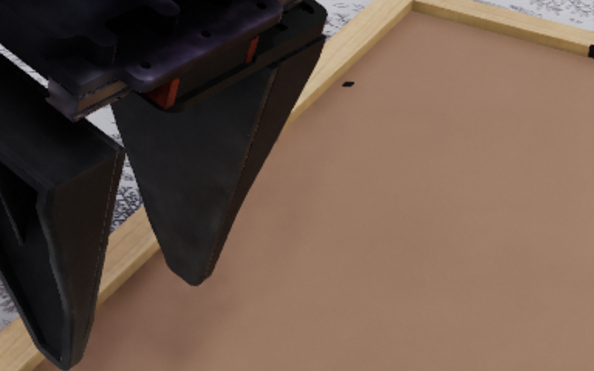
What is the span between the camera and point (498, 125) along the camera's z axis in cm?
56.9

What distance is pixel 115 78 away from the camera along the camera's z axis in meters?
0.303

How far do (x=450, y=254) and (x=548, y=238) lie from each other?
3.8cm

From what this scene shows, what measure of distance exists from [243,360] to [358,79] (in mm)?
190

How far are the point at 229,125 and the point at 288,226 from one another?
0.465ft

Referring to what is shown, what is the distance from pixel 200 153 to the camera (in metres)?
0.372

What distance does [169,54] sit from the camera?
31.0 cm

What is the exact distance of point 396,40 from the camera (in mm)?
626

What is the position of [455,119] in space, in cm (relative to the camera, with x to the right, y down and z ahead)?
(6.3, -2.6, 57.1)

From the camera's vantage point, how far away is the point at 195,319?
1.483ft

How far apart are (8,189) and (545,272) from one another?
8.78 inches

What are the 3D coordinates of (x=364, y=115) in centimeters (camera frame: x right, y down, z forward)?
(2.7, -2.8, 56.9)

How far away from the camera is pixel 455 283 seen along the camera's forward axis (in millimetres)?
478

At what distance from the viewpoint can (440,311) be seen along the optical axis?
0.465 metres

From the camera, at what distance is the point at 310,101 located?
572 mm

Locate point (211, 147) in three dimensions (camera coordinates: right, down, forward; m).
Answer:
(-0.022, -0.010, 0.369)

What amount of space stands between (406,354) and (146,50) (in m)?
0.172
